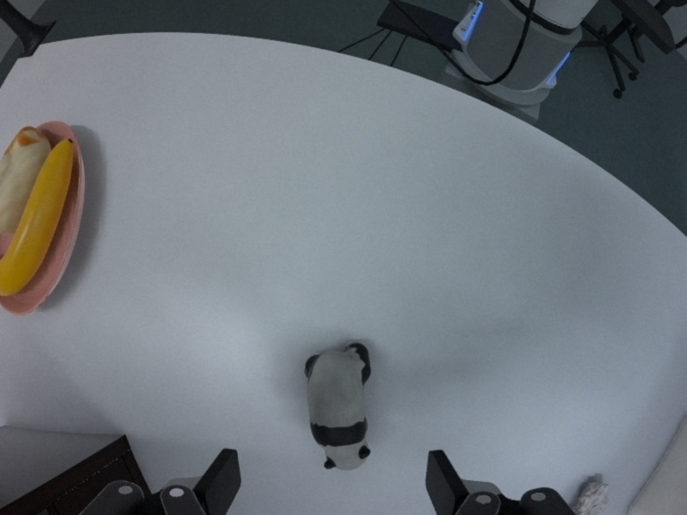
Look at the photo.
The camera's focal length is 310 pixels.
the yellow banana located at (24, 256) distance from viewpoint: 172 millimetres
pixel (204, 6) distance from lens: 1091 millimetres
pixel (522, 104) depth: 371 millimetres
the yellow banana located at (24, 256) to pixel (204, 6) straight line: 1609 millimetres
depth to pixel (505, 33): 284 millimetres
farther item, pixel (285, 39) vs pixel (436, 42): pixel (285, 39)
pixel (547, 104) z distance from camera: 1045 millimetres
